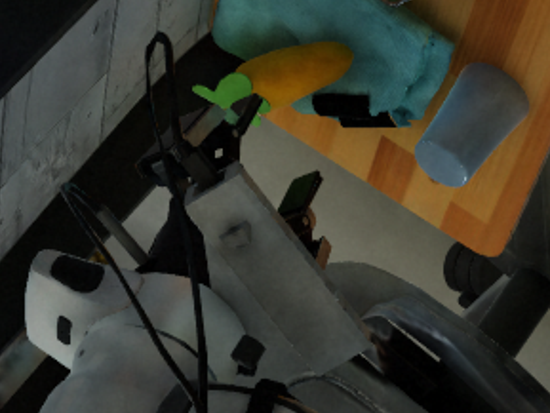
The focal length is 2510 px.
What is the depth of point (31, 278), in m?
1.43
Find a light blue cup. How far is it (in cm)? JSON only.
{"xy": [465, 149], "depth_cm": 151.0}
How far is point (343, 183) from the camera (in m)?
2.93
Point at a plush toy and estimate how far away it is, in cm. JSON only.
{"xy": [301, 75], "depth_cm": 159.6}
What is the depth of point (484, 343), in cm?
217.9
